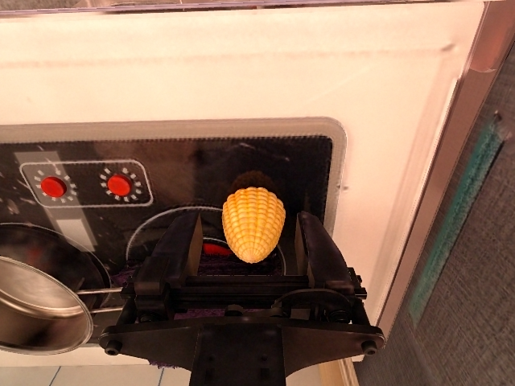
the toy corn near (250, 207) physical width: 3 centimeters.
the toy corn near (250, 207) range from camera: 14 centimeters.
